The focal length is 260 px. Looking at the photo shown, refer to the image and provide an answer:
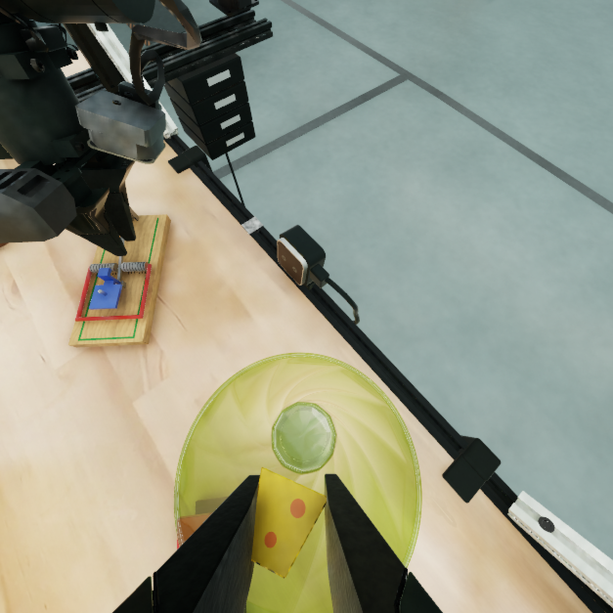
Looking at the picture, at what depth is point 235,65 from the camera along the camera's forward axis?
471mm

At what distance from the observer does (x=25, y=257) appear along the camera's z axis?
1.020 feet

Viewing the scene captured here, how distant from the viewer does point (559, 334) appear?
3.687ft

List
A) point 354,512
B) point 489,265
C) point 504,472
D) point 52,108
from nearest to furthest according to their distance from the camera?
point 354,512 → point 52,108 → point 504,472 → point 489,265

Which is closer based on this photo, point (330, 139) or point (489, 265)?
point (489, 265)

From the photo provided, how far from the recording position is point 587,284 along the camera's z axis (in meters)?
1.213

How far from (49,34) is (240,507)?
0.261 meters

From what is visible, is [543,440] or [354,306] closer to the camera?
[354,306]

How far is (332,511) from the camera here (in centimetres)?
6.0

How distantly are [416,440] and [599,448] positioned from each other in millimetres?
1296

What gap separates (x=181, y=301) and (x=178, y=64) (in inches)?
16.65

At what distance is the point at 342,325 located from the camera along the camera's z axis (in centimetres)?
28.2

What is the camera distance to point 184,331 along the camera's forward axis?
10.88 inches

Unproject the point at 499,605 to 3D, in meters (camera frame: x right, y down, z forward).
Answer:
(0.146, 0.226, 0.196)

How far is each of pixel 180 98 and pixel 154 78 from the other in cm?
7.0

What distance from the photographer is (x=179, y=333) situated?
0.276 m

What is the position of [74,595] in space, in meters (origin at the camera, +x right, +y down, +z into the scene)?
(-0.177, 0.220, 0.200)
